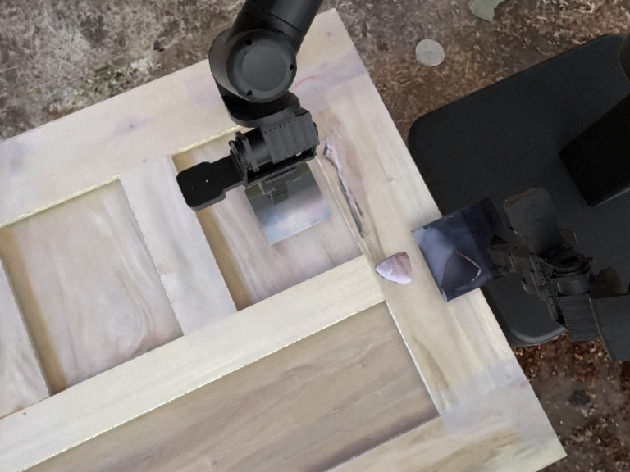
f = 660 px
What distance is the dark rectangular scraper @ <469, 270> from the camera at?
101.0 cm
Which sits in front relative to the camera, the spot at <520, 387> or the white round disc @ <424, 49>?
The spot at <520, 387>
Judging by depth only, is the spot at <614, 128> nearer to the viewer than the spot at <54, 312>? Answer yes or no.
No
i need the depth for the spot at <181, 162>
106.1 cm
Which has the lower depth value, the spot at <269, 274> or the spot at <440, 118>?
The spot at <269, 274>
